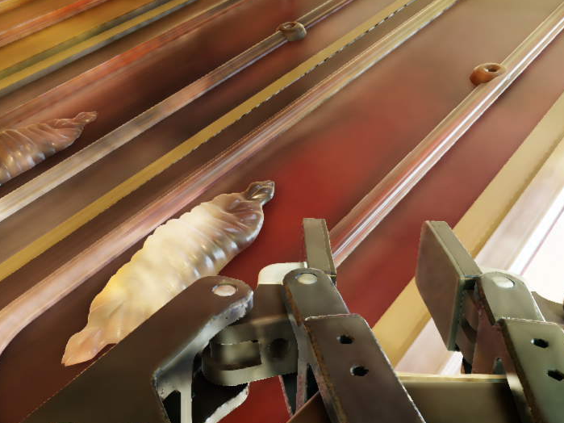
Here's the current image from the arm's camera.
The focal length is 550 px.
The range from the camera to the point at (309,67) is 46.0 centimeters.
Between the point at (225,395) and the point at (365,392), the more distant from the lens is the point at (225,395).
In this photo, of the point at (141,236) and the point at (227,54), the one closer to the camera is the point at (141,236).
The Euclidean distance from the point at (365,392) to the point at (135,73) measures 46.7 centimeters.
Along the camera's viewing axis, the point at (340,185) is 33.8 centimeters out.
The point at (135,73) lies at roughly 50.0 centimeters from the camera.
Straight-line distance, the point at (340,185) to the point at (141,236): 12.1 centimeters.
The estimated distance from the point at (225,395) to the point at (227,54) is 43.0 centimeters.
